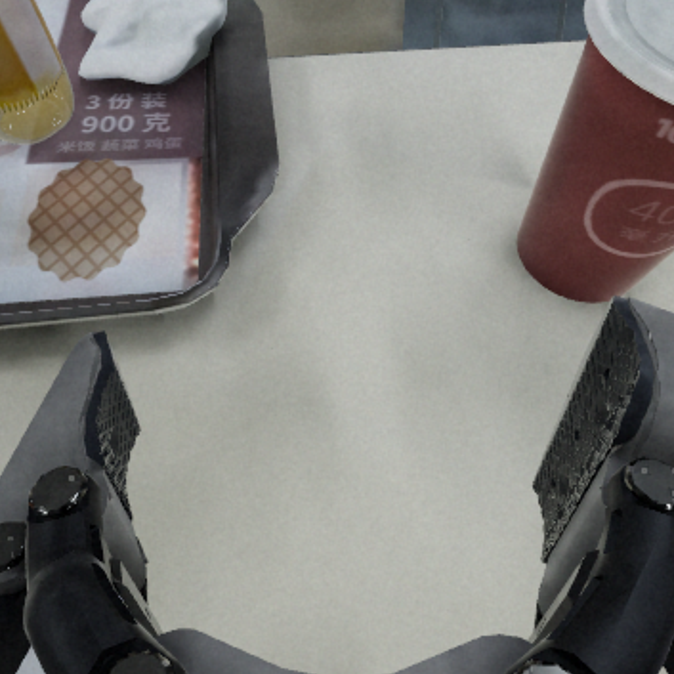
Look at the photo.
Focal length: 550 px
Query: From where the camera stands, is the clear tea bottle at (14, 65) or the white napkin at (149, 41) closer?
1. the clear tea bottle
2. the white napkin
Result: 1
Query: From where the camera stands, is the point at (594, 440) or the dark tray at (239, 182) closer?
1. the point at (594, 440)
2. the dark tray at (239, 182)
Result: 1
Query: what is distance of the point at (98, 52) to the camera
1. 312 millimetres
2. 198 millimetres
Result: 1
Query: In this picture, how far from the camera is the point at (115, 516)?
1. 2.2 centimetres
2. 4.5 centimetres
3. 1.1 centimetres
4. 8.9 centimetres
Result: 4
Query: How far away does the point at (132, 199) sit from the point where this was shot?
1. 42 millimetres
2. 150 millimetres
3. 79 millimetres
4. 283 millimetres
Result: 4
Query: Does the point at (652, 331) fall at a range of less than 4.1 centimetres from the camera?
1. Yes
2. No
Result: 2
